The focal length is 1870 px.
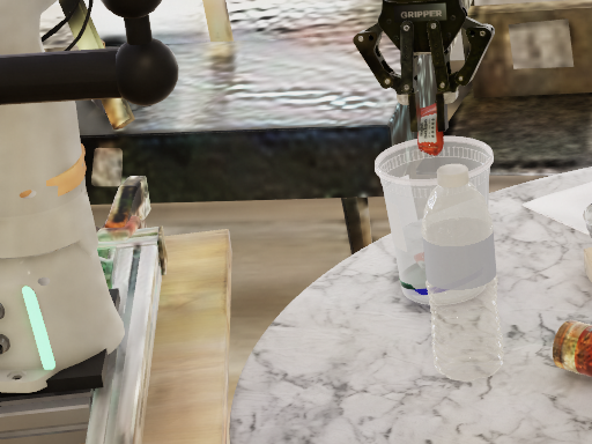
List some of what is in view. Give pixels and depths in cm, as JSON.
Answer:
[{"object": "clear water bottle", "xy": [451, 222], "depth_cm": 162.2}]

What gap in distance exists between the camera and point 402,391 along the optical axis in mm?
1681

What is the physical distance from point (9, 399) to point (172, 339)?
0.201m

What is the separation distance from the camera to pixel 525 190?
6.816 ft

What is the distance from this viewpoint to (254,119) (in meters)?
3.366

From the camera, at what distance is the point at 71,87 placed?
40.39 inches

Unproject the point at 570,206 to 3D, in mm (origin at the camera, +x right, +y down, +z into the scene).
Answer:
(295, -17, 2013)

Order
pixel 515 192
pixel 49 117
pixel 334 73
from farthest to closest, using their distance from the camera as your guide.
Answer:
pixel 334 73 > pixel 515 192 > pixel 49 117

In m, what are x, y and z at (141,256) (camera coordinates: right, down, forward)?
(-0.149, 0.033, 1.807)

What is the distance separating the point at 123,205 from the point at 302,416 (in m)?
0.338

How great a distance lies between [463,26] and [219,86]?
1834 millimetres

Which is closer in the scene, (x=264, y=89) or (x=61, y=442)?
(x=61, y=442)

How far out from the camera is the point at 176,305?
5.835 ft

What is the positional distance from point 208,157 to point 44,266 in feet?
5.970

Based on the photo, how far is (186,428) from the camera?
1553 mm

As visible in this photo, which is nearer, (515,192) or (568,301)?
(568,301)

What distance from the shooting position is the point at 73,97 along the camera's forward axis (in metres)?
1.032

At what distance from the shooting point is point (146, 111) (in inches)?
136.83
